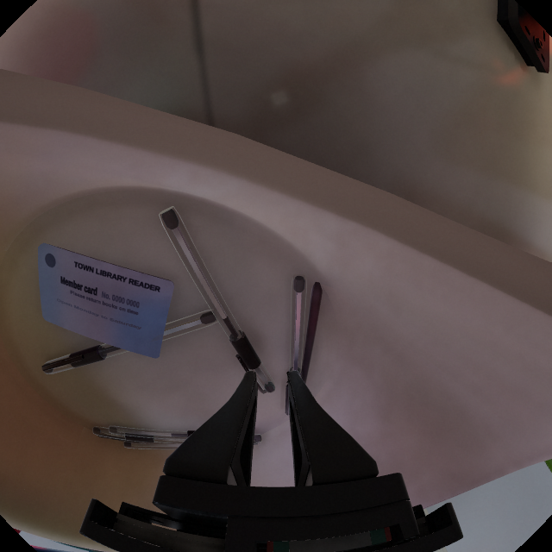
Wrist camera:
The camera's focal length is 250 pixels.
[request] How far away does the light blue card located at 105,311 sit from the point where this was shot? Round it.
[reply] approximately 12 cm
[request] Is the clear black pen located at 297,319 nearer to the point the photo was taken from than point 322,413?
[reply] no
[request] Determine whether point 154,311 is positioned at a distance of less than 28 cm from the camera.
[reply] yes
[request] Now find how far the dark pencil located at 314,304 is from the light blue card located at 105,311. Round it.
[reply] approximately 12 cm
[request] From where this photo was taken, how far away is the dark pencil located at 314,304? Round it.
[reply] approximately 15 cm
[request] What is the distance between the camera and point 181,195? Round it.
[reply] approximately 10 cm
